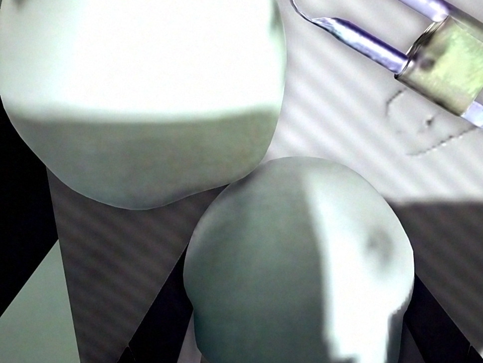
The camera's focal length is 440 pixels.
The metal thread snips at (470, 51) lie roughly 3 inches from the fingertips.
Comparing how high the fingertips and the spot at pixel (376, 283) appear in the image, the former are higher.
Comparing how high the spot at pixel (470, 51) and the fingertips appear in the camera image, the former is higher.
